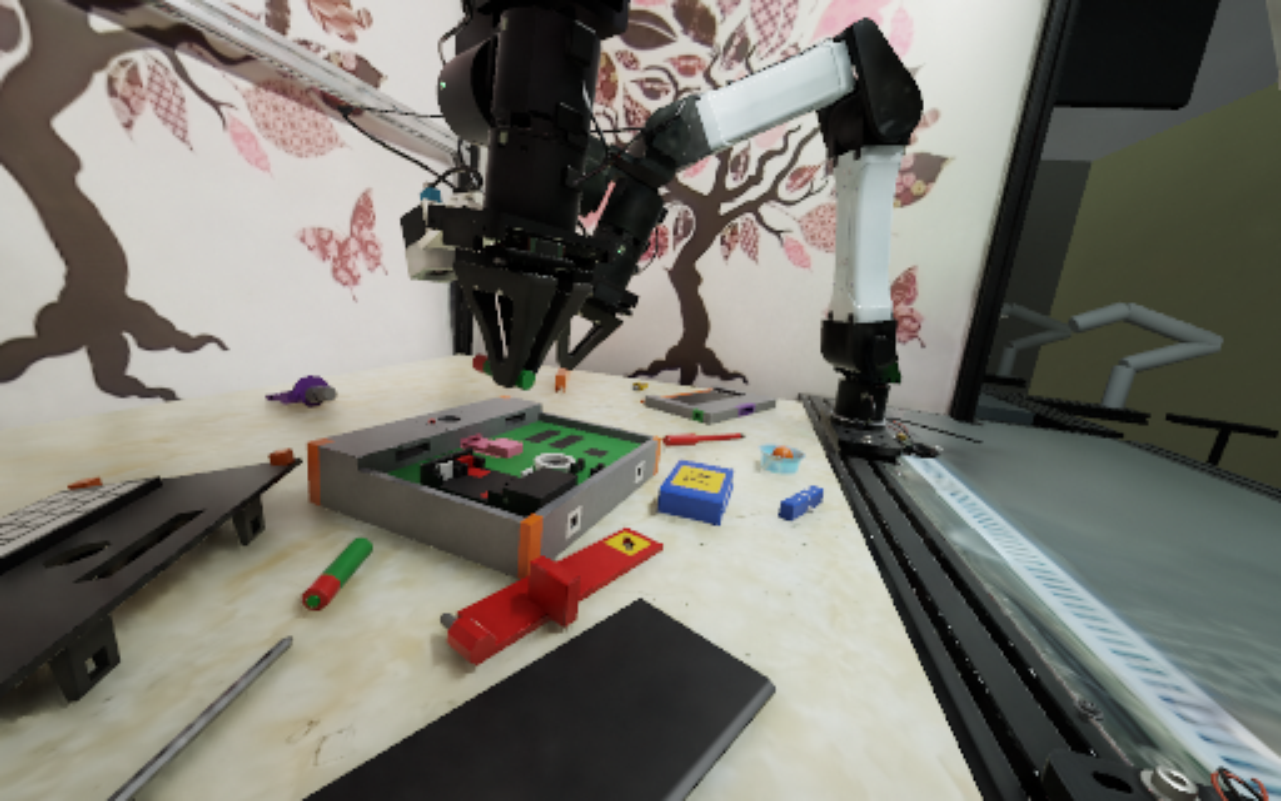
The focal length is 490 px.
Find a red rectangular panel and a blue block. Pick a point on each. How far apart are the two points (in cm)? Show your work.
Red rectangular panel: at (521, 617), depth ≈ 24.1 cm
Blue block: at (681, 496), depth ≈ 37.3 cm
Difference across the image ≈ 9.5 cm
Depth difference = 37.3 - 24.1 = 13.2 cm
Distance = √(difference across the image² + depth difference²) = √(9.5² + 13.2²) = 16.3 cm
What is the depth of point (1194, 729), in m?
0.216
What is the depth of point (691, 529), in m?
0.363
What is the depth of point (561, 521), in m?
0.302
